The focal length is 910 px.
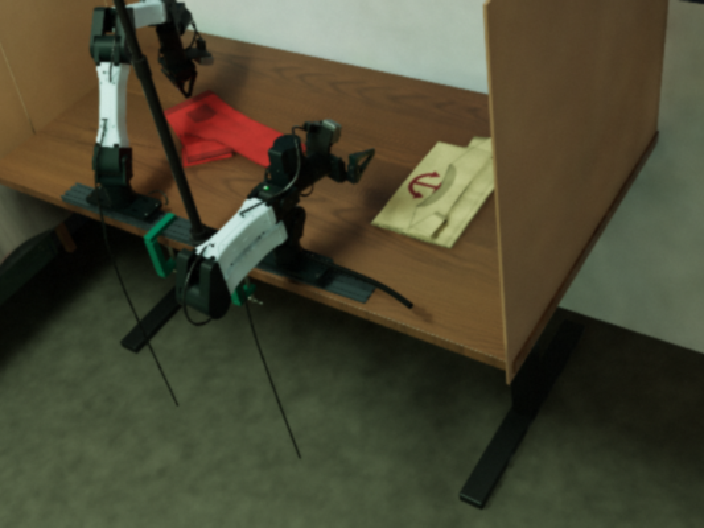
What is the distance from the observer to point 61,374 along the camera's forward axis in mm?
2949

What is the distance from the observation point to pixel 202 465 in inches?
102.60

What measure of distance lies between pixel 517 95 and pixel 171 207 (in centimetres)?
112.6

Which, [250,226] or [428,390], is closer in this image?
[250,226]

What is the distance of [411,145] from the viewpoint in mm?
2300

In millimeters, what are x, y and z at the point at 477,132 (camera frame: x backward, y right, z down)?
(-2297, 316, -331)

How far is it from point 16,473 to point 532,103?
1.970 metres

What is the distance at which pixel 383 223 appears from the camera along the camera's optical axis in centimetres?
208.9

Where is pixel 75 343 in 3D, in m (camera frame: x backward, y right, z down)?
(-3.038, -0.912, 0.264)

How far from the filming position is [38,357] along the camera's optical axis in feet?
9.911

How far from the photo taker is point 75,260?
131.75 inches

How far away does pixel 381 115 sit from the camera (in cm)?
241.5

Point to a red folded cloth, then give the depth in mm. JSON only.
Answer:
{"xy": [201, 119], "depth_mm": 2513}

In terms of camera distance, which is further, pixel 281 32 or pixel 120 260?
pixel 120 260

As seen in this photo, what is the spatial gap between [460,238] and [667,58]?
24.54 inches

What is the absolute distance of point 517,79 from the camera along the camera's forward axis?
1.380 metres

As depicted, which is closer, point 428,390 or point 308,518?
point 308,518

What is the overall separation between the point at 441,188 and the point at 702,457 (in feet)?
3.305
